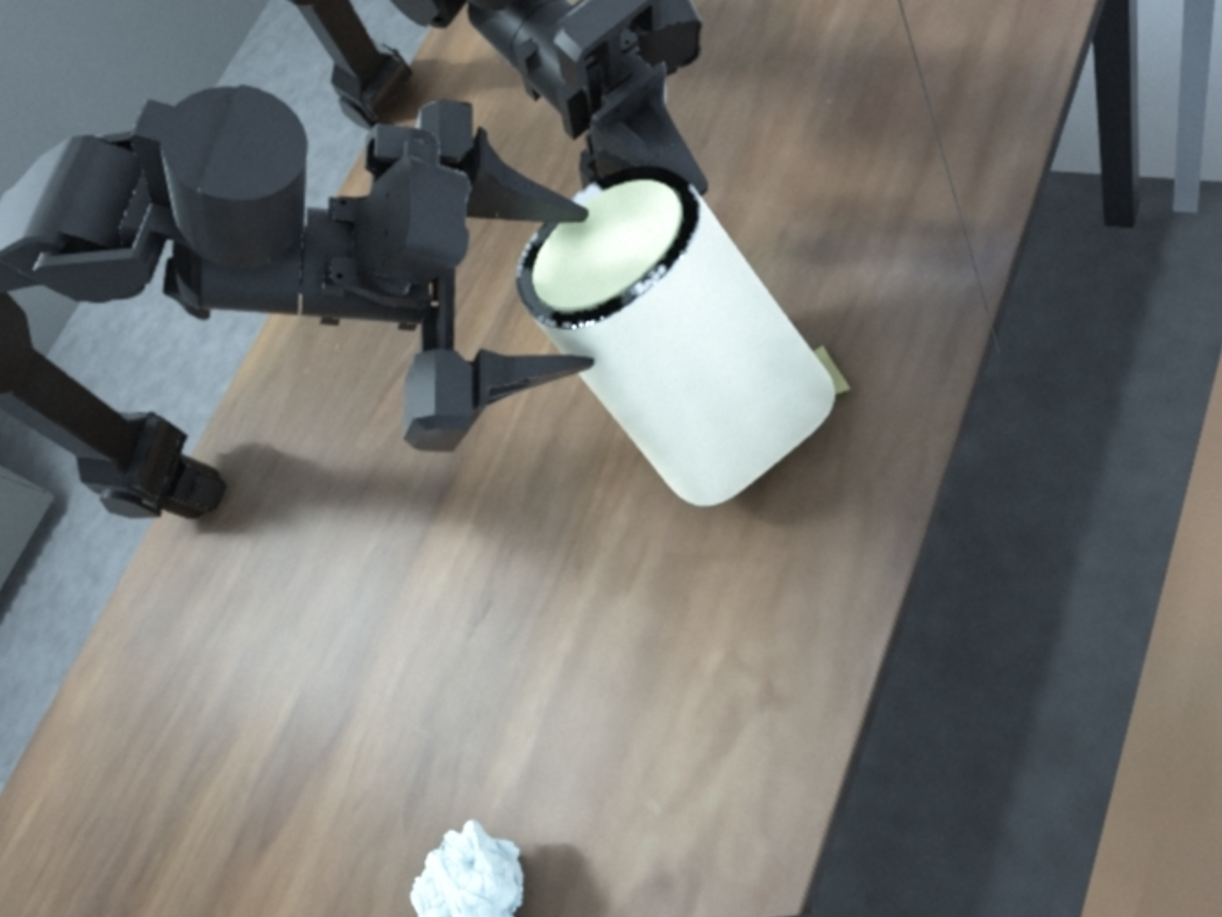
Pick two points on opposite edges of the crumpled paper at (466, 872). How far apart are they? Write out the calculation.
Actual span ≈ 6.3 cm
Edges: (424, 872), (522, 872)
Span in pixels = 522 - 424 = 98 px
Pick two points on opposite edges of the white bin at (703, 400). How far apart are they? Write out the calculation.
Actual span ≈ 11.6 cm
Edges: (595, 394), (750, 268)
Span in pixels = √((750 - 595)² + (394 - 268)²) = 200 px
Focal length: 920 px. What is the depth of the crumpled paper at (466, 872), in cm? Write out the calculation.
Depth = focal length · actual span / span in pixels = 920 · 6.3 / 98 = 59.1 cm
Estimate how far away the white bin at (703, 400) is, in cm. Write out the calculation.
Depth = focal length · actual span / span in pixels = 920 · 11.6 / 200 = 53.4 cm
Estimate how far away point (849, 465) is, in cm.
62.5
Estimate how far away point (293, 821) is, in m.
0.706
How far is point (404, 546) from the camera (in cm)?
77.5
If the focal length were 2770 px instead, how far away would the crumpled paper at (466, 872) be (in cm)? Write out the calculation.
Depth = focal length · actual span / span in pixels = 2770 · 6.3 / 98 = 178.1 cm
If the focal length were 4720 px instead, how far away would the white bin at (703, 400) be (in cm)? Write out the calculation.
Depth = focal length · actual span / span in pixels = 4720 · 11.6 / 200 = 273.8 cm
